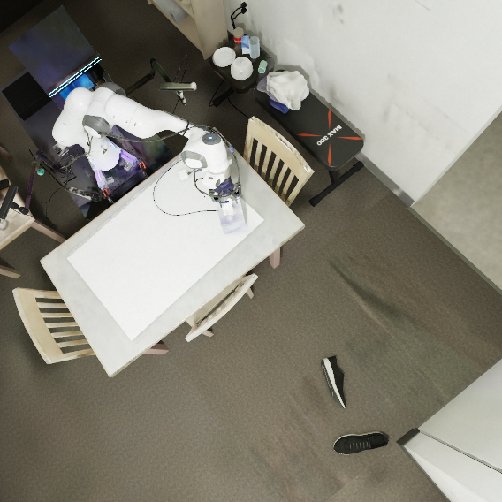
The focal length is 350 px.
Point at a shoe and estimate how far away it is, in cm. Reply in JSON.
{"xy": [346, 447], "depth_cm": 208.3}
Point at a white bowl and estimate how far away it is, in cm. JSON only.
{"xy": [241, 70], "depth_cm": 232.6}
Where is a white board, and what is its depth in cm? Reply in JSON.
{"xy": [181, 251], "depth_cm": 178.6}
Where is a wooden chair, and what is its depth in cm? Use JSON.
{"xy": [284, 149], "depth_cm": 171.5}
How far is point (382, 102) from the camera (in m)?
1.983
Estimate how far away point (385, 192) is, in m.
2.470
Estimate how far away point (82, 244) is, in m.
1.877
